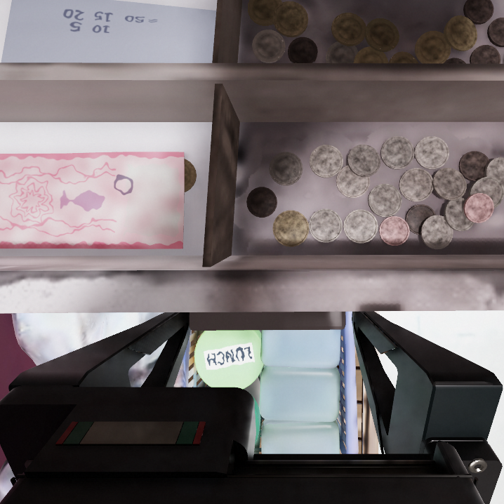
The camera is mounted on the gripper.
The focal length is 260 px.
Q1. Fingertips to the loose coin at <429, 149>: how far?
A1. 15.3 cm away.

Q2. What depth would a depth sensor at the camera report for the pink banknote at <29, 206>?
A2. Around 17.6 cm.

Q3. How much does the wrist need to advance for the fingertips to be even with the surface at <159, 229>?
A3. That'd be 3.0 cm.

Q4. Please report the left/right offset of the pink banknote at <29, 206> from the gripper.
A4. It comes to 16.5 cm left.

Q5. Lateral shift needed to align the end effector with the surface at <159, 229>?
A5. Around 7.5 cm left.

Q6. Say whether I should move up or down, in my camera's view, to point at the pink banknote at <29, 206>.
A6. Nudge it up.

